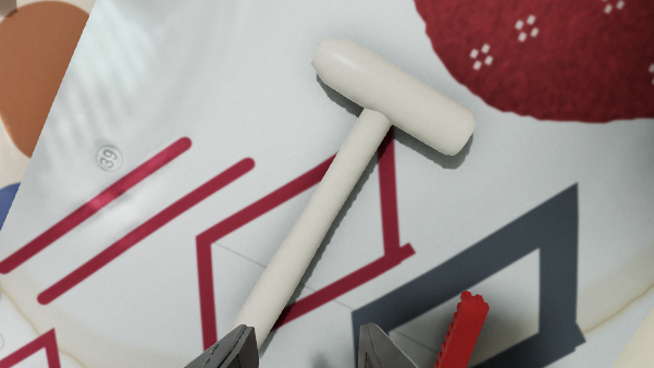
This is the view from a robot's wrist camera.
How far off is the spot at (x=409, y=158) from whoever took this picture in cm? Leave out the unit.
17

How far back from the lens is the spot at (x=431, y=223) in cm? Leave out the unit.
17

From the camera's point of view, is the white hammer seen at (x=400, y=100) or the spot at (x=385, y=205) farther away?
spot at (x=385, y=205)

